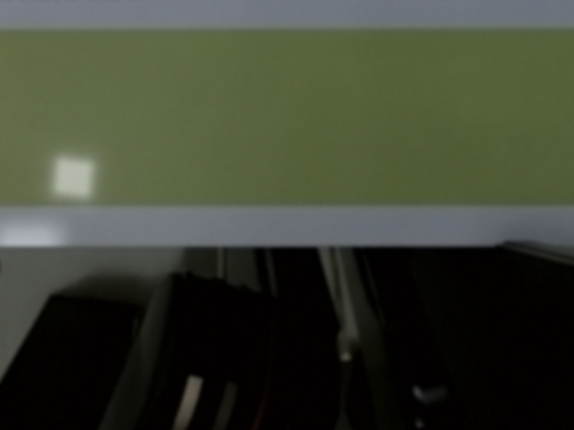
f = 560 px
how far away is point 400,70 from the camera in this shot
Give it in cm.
Approx. 7 centimeters
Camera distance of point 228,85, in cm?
Approx. 7 centimeters
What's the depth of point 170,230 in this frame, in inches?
Approx. 3 inches
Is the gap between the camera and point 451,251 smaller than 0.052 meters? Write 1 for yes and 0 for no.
0
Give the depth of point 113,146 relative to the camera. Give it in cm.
Approx. 7 centimeters
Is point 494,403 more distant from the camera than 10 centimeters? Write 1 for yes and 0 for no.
0
